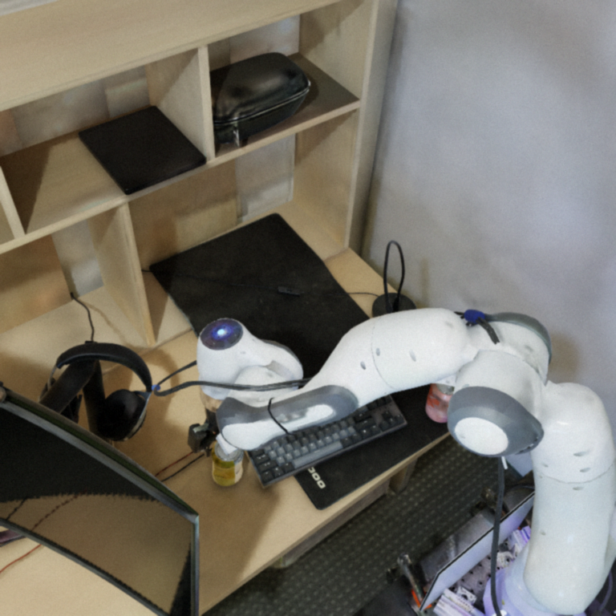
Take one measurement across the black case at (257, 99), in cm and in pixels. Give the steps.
Real span ≈ 14.5 cm
Endpoints: (244, 59), (267, 128)
Span in the image = √((267 - 244)² + (128 - 59)²) = 73 px
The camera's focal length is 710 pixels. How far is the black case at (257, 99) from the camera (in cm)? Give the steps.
Depth = focal length · real span / span in the image = 710 · 14.5 / 73 = 141.0 cm
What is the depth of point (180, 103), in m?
1.400
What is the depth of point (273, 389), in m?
1.074
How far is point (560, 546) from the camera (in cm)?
100.1
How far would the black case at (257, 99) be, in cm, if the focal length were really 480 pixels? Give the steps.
Depth = focal length · real span / span in the image = 480 · 14.5 / 73 = 95.3 cm
